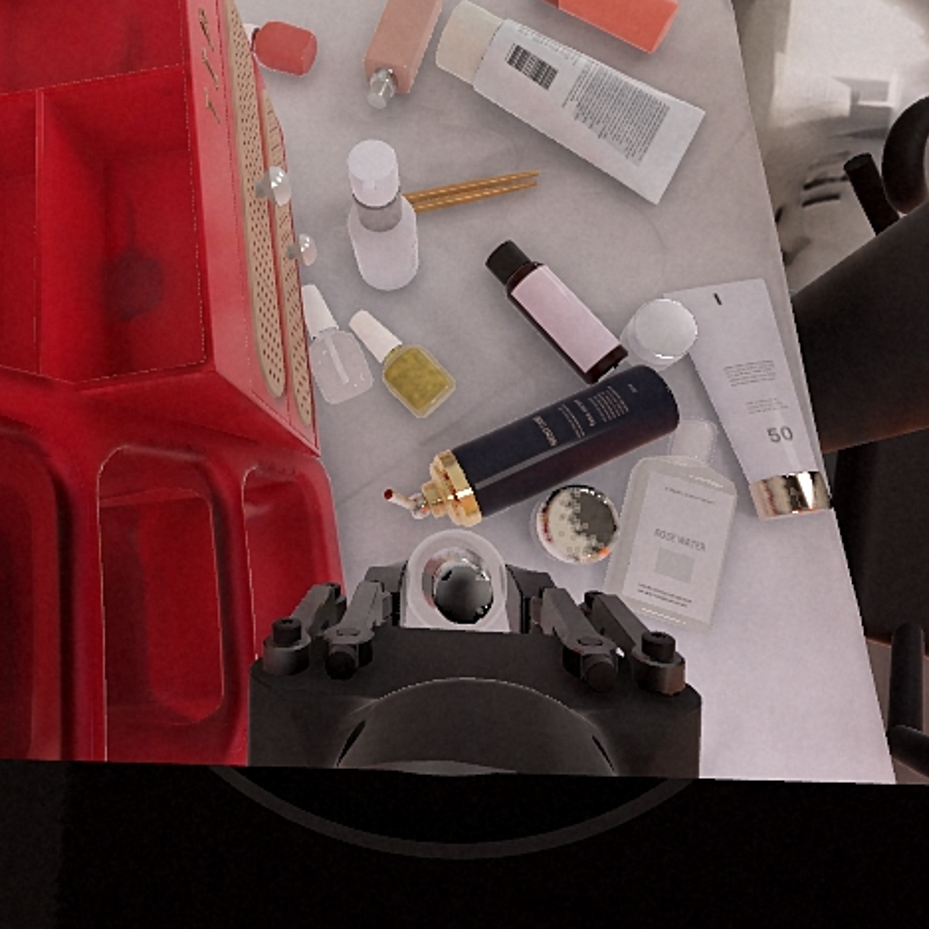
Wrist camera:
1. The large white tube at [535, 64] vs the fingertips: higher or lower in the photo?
Higher.
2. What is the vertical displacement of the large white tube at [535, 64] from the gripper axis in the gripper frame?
0.280 m up.
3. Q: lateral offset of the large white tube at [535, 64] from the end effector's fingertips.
0.053 m right.
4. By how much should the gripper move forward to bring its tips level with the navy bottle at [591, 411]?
0.071 m.
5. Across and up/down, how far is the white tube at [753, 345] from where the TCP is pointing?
0.175 m right, 0.101 m up.
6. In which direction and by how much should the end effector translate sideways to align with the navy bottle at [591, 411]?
0.073 m right.
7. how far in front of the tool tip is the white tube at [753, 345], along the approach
0.111 m.
